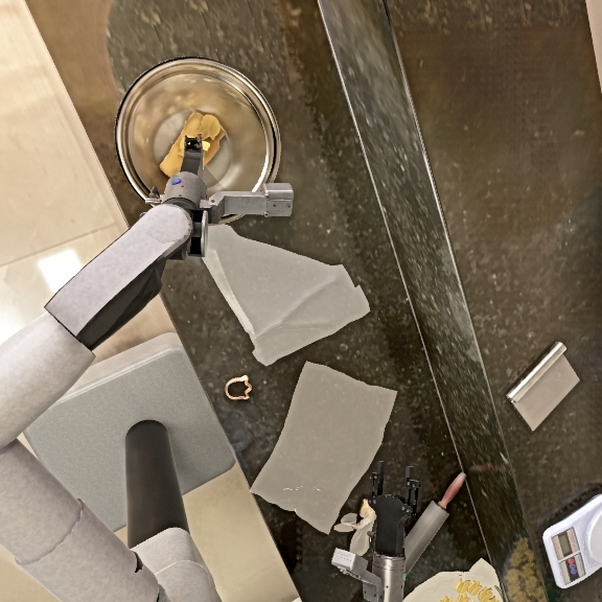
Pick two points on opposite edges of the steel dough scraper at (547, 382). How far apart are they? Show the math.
Real span ~ 15.2 cm
Opposite edges: (518, 414), (568, 361)
Span in the image = sqrt((568 - 518)**2 + (414 - 361)**2) = 73 px
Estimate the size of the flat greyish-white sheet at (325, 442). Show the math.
Real span ~ 31.4 cm
Opposite edges: (295, 512), (354, 378)
Span in the image = sqrt((354 - 295)**2 + (512 - 378)**2) = 146 px
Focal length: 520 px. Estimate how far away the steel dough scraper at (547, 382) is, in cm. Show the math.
Depth = focal length * real span / span in the image = 520 * 15.2 / 73 = 108.3 cm
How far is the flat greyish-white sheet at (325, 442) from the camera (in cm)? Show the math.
Depth = focal length * real span / span in the image = 520 * 31.4 / 146 = 111.8 cm
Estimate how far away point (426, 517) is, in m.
1.23
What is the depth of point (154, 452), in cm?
139.0
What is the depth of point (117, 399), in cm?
155.6
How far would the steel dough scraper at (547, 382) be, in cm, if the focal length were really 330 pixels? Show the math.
Depth = focal length * real span / span in the image = 330 * 15.2 / 73 = 68.7 cm
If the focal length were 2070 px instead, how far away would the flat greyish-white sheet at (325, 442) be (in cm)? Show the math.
Depth = focal length * real span / span in the image = 2070 * 31.4 / 146 = 445.2 cm
